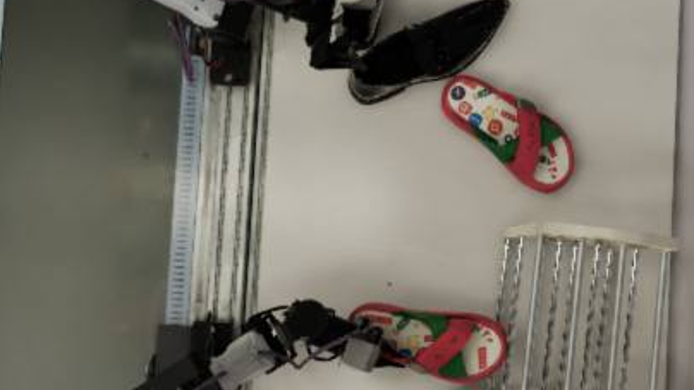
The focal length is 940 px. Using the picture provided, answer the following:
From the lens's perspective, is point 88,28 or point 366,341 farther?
point 88,28

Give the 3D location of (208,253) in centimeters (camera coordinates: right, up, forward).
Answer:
(-24.3, -10.2, 165.2)

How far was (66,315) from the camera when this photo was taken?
5.429 feet

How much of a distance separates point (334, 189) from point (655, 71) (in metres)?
0.594

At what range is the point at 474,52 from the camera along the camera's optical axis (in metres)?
1.634

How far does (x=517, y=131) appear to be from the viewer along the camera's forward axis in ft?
5.306

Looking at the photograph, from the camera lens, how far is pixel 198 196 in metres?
1.659

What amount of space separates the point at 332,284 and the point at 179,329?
0.277 metres

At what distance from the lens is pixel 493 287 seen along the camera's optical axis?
163.6 centimetres

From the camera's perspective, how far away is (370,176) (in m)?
1.656

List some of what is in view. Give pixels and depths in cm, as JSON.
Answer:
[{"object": "shoe shelf", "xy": [619, 236], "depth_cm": 120.9}, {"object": "black leather shoe", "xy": [442, 43], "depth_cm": 159.2}, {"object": "red flip flop", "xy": [548, 162], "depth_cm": 161.4}]

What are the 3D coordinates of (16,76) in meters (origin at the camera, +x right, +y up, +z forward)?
(-0.593, 0.213, 1.685)

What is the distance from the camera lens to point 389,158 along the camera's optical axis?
1656mm

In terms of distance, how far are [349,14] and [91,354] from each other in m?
0.747

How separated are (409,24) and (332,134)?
0.237m

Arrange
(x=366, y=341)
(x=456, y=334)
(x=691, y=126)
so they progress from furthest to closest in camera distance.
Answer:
(x=691, y=126) → (x=456, y=334) → (x=366, y=341)

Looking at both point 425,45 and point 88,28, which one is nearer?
point 425,45

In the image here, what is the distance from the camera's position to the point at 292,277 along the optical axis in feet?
5.412
